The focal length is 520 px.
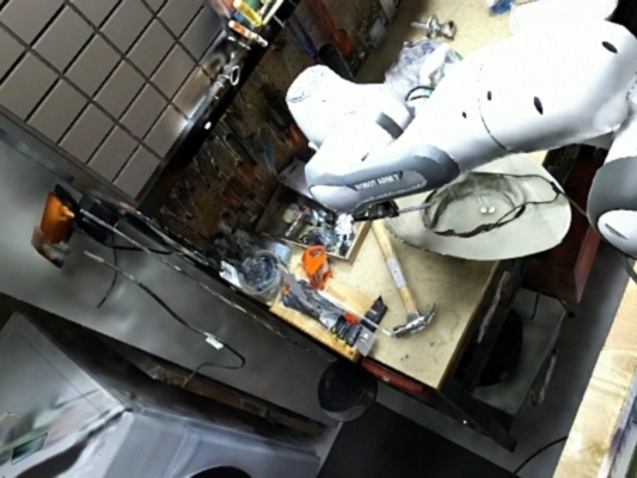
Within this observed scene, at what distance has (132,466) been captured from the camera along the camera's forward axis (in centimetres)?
126.0

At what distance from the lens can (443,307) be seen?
107.2cm

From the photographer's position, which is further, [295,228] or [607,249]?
[607,249]

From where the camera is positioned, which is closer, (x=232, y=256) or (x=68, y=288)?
(x=68, y=288)

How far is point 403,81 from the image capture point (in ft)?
4.13

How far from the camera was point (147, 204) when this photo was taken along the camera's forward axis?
0.82 meters

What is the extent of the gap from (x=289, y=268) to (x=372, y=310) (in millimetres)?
276

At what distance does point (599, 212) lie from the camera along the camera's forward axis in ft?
1.30

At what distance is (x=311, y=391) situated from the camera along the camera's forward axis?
72.96 inches

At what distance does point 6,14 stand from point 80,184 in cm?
36.9

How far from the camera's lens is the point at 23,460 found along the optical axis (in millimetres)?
1347

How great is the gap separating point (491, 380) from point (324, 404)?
465mm

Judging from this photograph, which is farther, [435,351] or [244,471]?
[244,471]

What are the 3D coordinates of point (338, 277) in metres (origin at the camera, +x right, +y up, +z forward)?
(0.048, -0.092, 1.229)

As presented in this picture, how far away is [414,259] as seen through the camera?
3.798 feet

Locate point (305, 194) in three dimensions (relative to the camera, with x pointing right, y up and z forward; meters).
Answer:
(-0.033, 0.114, 1.331)

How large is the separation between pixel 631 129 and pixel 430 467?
1.69 metres
